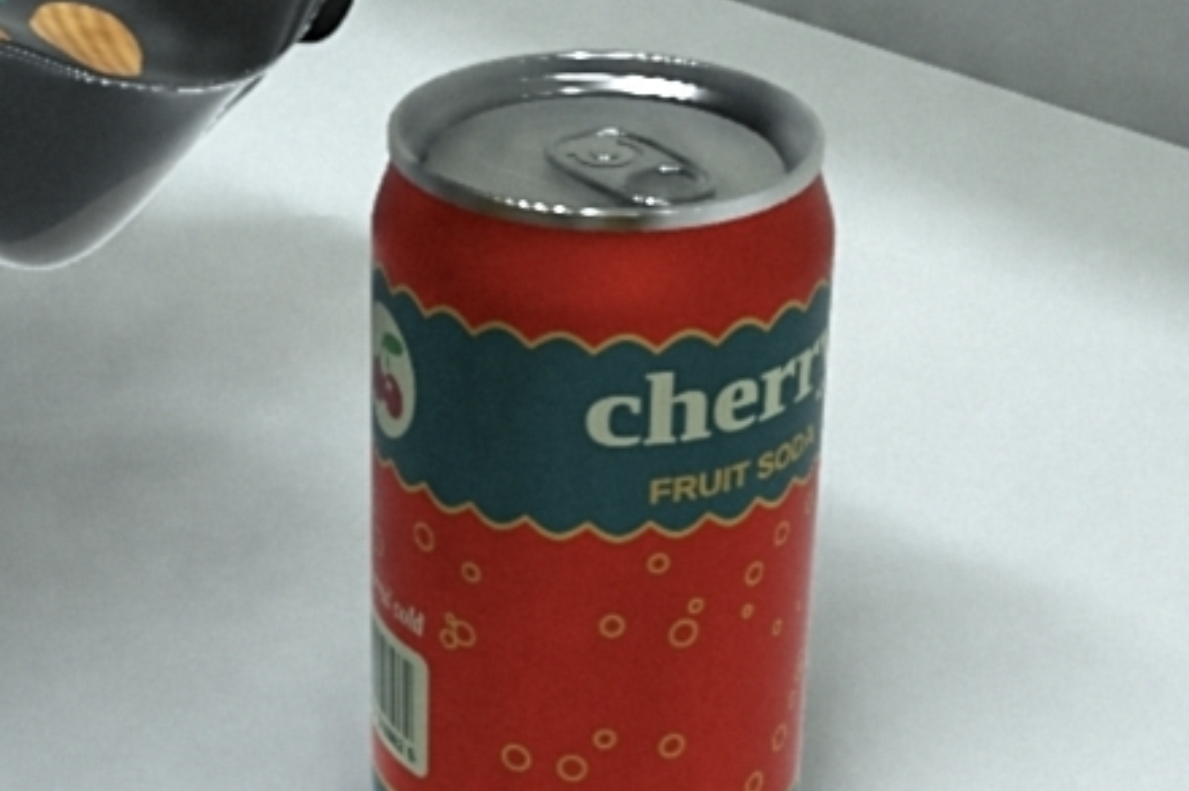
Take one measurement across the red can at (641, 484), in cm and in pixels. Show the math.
True size ~ 5.6 cm
Opposite edges: (370, 484), (818, 484)
Size in pixels = 818 - 370 = 448 px
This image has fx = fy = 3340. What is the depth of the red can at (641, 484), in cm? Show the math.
Depth = focal length * true size / size in pixels = 3340 * 5.6 / 448 = 41.8 cm
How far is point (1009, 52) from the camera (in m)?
0.696
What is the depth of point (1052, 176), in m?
0.657
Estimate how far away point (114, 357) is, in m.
0.582
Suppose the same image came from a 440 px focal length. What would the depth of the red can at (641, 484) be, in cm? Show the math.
Depth = focal length * true size / size in pixels = 440 * 5.6 / 448 = 5.5 cm
